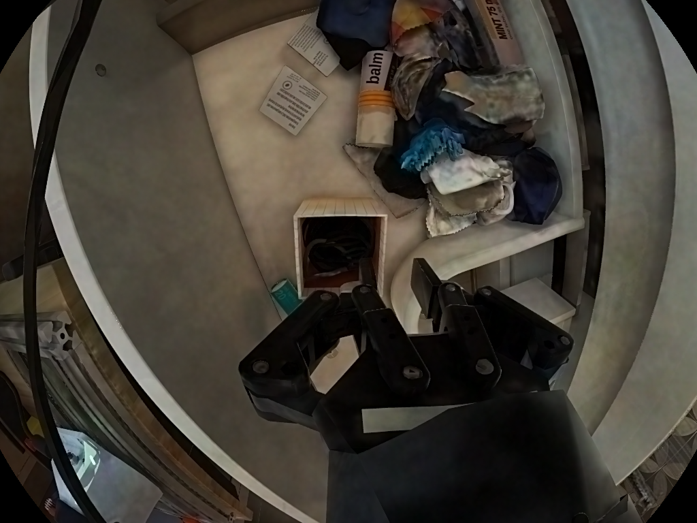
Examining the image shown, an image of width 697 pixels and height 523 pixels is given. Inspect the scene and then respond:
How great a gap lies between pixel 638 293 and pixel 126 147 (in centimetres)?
37.6

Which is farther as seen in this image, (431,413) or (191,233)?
(191,233)

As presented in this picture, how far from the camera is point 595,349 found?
0.638ft

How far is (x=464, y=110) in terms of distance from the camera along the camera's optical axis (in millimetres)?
179

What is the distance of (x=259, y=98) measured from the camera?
8.45 inches

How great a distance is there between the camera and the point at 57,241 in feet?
0.657

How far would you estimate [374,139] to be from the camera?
0.205 m

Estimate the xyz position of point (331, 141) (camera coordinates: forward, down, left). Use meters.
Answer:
(0.235, -0.111, 0.016)

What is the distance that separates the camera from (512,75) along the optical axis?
0.151m

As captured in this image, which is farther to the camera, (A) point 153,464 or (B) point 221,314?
(A) point 153,464

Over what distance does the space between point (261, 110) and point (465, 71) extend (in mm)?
185

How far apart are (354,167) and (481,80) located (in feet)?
0.459

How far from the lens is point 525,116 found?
0.549 feet

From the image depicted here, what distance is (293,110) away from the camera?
22.0cm

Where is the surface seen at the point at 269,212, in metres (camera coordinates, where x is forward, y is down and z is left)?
(0.256, -0.048, 0.077)

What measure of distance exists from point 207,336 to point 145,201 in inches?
3.59

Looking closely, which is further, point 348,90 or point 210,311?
point 348,90

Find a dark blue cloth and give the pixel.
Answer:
[533, 172]
